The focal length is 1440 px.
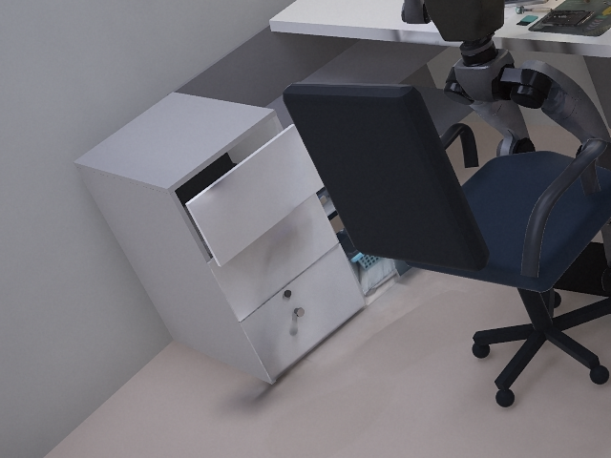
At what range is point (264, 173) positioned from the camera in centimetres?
398.0

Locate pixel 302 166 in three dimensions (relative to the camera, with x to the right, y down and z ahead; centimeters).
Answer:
(-0.9, -17.6, 404.8)

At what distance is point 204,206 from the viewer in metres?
3.89

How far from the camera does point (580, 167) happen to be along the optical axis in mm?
3344

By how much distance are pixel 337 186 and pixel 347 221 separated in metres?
0.11

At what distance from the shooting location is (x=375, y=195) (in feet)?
11.22

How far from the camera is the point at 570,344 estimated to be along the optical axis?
3629 mm

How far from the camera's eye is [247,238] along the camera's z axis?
3982 mm

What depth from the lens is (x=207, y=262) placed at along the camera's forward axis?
4.01 metres

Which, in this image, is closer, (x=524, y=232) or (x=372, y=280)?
(x=524, y=232)

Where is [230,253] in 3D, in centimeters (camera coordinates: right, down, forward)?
(-20.6, 6.7, 395.8)

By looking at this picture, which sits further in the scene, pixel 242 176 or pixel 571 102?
pixel 242 176

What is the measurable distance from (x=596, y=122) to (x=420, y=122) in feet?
2.52

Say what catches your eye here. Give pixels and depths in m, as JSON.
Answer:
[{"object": "dark phone component", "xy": [579, 16], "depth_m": 3.681}, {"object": "green mat", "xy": [597, 30], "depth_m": 3.587}, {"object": "black office chair", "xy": [423, 203], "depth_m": 3.307}, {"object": "white cabinet", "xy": [281, 338], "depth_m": 4.190}]

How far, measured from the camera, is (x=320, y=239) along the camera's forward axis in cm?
421.3

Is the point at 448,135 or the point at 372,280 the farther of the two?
the point at 372,280

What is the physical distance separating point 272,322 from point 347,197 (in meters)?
0.76

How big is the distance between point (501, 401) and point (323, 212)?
865 mm
